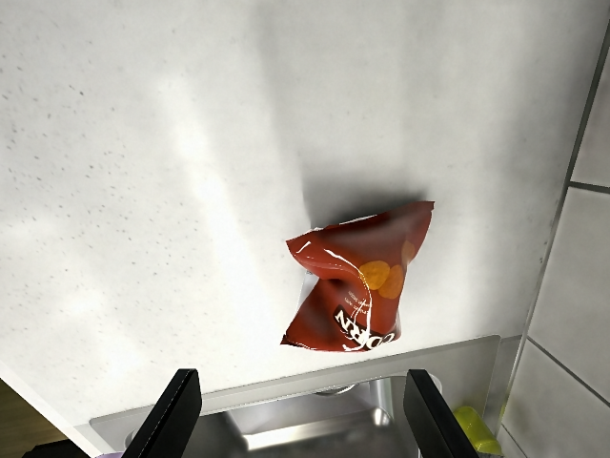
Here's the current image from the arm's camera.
range offset point (x=462, y=373) behind point (x=270, y=135) - 13.3cm.
depth difference (point (x=81, y=393) farther than the red chip bag located at (x=363, y=281)) - 11.0cm.
sensor-to-point (x=578, y=349) distance - 23.1cm.
point (x=116, y=414) depth value - 29.1cm.
distance camera to point (x=83, y=62) - 15.1cm.
point (x=81, y=393) ↔ the red chip bag located at (x=363, y=281) distance - 37.2cm.
